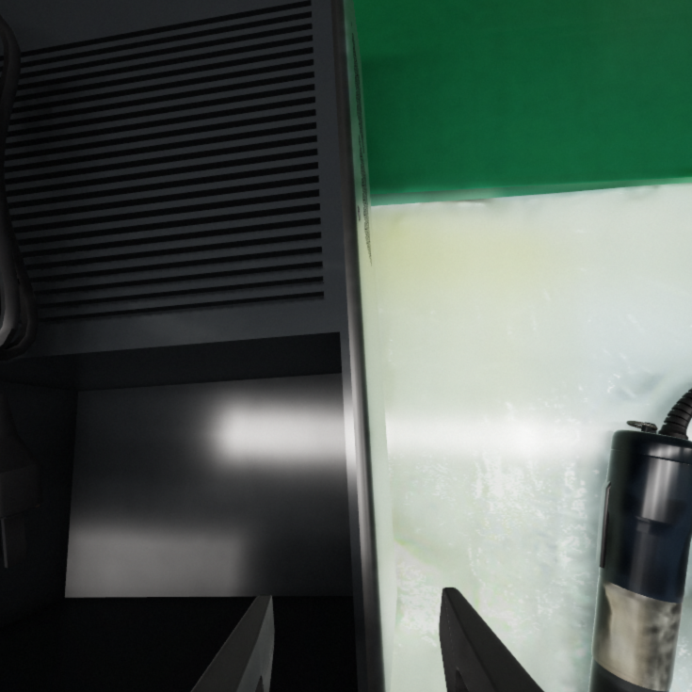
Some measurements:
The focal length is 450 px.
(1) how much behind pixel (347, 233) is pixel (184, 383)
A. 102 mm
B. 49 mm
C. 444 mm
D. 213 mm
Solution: A. 102 mm
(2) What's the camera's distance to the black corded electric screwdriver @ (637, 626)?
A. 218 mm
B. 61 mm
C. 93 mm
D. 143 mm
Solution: A. 218 mm
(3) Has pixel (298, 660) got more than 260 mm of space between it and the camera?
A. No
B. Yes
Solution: A. No
